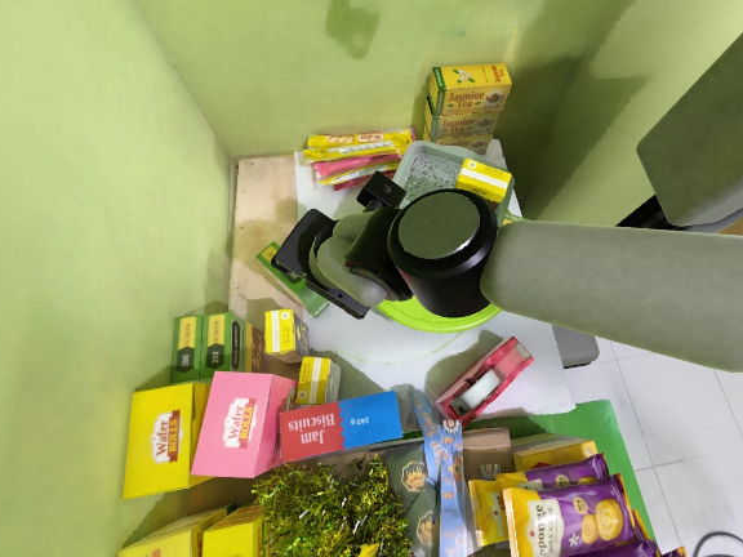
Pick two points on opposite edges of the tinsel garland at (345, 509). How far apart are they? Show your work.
Real size ≈ 16.8 cm
Edges: (262, 517), (402, 504)
Apparent size = √((402 - 262)² + (517 - 504)²) = 141 px
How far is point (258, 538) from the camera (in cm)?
36.7
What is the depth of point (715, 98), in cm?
46.1
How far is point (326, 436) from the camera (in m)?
0.40
